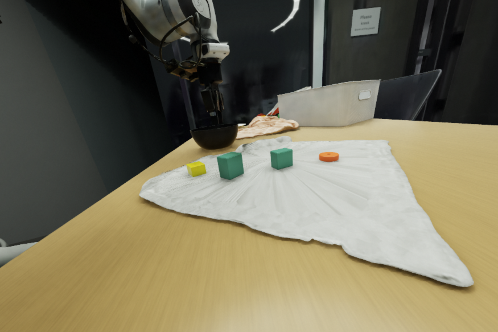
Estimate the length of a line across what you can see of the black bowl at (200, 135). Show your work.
True span ~ 14.5 cm
Opposite edges: (194, 140), (237, 134)
Span in pixels = sqrt((237 - 194)**2 + (140 - 134)**2) = 43 px
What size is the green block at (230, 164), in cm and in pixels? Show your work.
True span ~ 4.9 cm
Opposite edges: (228, 152), (233, 178)
Span in pixels = sqrt((233 - 228)**2 + (178 - 152)**2) = 26 px
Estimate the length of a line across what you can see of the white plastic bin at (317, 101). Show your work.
True span ~ 16.4 cm
Opposite edges: (328, 85), (334, 126)
Span in pixels = sqrt((334 - 328)**2 + (126 - 85)**2) = 41 px
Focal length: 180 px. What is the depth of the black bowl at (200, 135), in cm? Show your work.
Distance from the camera = focal length * true span / span in pixels = 180 * 14.5 / 43 = 60.7 cm
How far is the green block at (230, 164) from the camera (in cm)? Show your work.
Distance from the camera = focal length * true span / span in pixels = 180 * 4.9 / 26 = 33.9 cm
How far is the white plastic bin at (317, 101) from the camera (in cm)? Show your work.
Distance from the camera = focal length * true span / span in pixels = 180 * 16.4 / 41 = 72.0 cm
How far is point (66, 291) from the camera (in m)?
0.14
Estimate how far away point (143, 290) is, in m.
0.13
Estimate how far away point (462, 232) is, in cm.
14.8
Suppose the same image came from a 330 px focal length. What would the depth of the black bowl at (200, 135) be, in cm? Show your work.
Distance from the camera = focal length * true span / span in pixels = 330 * 14.5 / 43 = 111.3 cm
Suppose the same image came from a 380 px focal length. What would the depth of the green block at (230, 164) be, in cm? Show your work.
Distance from the camera = focal length * true span / span in pixels = 380 * 4.9 / 26 = 71.6 cm
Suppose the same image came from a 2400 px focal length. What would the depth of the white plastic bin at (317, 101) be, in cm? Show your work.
Distance from the camera = focal length * true span / span in pixels = 2400 * 16.4 / 41 = 960.0 cm
